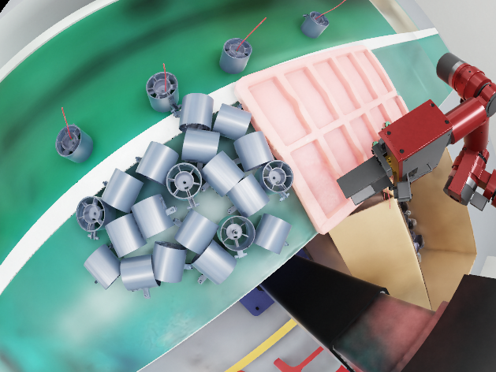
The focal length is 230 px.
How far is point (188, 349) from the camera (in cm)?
96.6
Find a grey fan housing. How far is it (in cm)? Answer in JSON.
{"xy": [247, 200], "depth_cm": 34.5}
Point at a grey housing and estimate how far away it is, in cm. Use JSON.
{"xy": [228, 56], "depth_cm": 34.1}
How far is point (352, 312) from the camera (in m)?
0.383
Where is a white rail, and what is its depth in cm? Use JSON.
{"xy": [53, 221], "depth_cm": 27.1}
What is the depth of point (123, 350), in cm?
30.6
